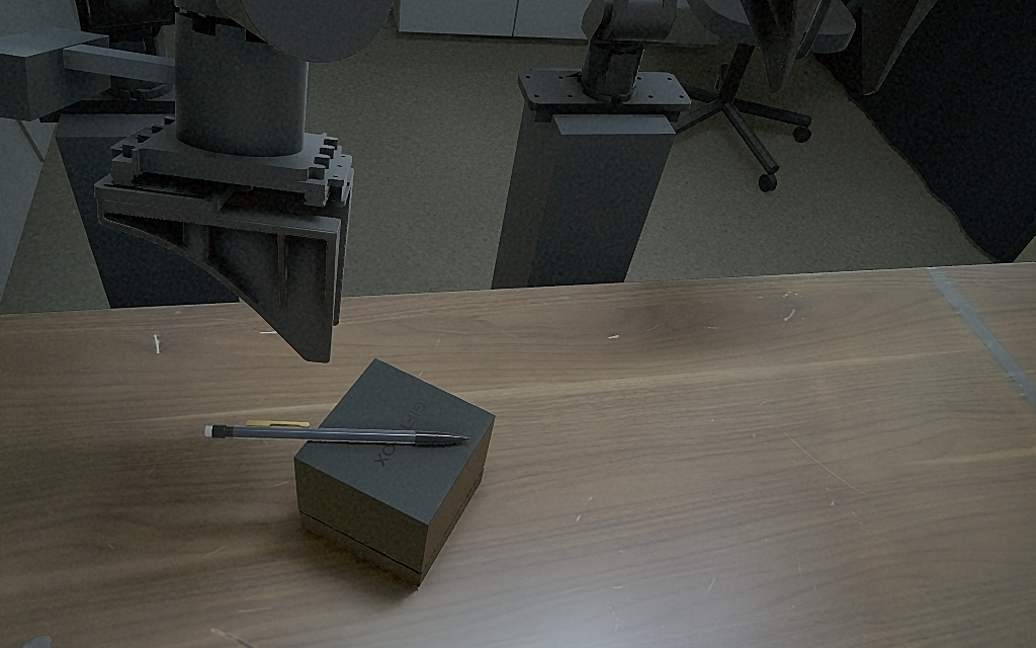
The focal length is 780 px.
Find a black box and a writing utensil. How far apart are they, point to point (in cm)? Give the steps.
Black box: at (368, 479), depth ≈ 44.3 cm
Writing utensil: at (249, 431), depth ≈ 44.4 cm
Difference across the image ≈ 7.3 cm
Depth difference = 44.4 - 44.3 = 0.1 cm
Total distance = √(difference across the image² + depth difference²) = √(7.3² + 0.1²) = 7.3 cm
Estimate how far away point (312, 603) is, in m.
0.47
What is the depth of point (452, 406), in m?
0.49
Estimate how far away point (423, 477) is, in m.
0.45
